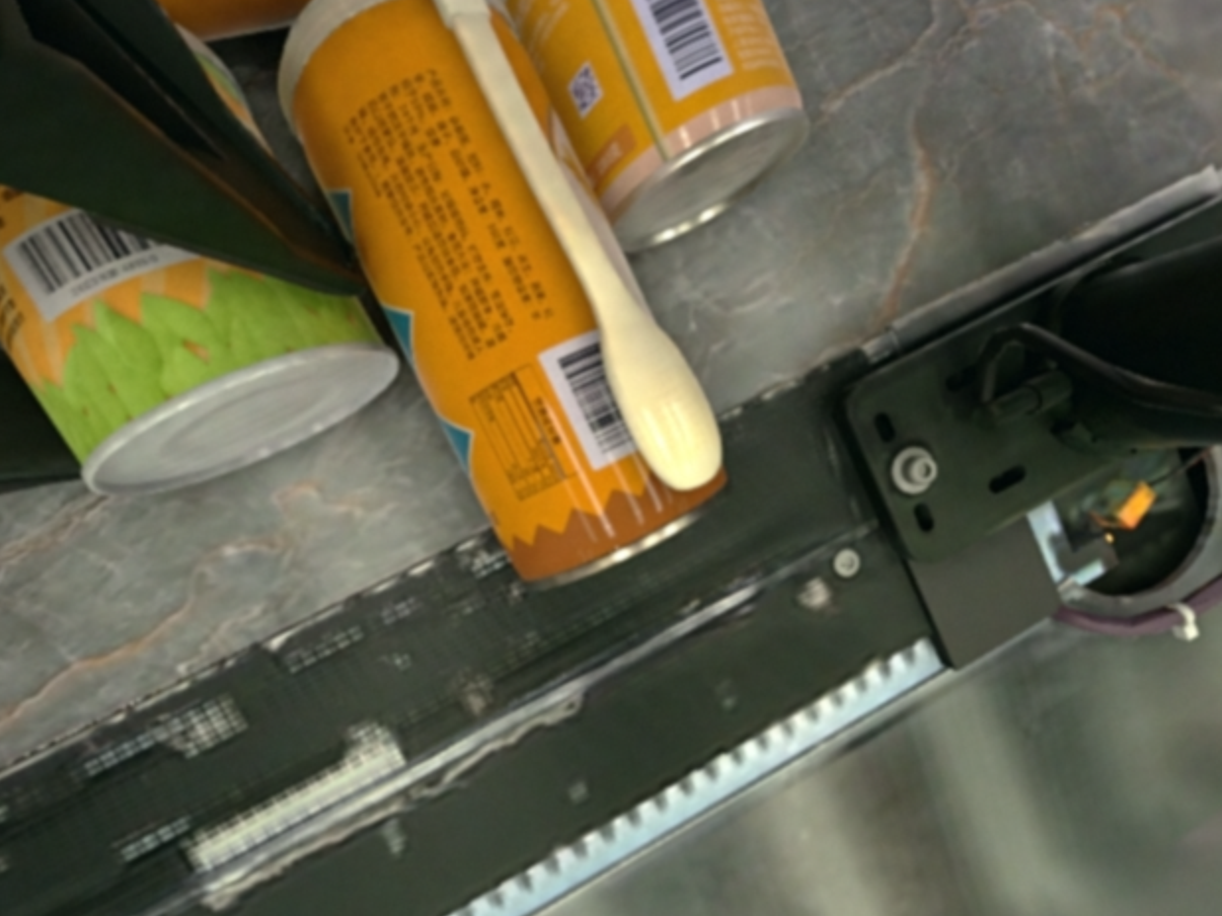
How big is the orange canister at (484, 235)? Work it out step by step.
Actual span ≈ 13.6 cm
Endpoints: (369, 8), (644, 550)
Apparent span = sqrt((644 - 369)^2 + (550 - 8)^2) = 608 px
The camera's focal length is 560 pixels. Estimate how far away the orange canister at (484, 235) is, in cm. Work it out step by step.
Distance = focal length * actual span / apparent span = 560 * 13.6 / 608 = 12.5 cm
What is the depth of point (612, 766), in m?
0.197
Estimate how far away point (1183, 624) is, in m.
0.212
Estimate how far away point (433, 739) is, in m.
0.191
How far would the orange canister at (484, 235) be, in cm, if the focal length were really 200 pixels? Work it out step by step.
Distance = focal length * actual span / apparent span = 200 * 13.6 / 608 = 4.5 cm
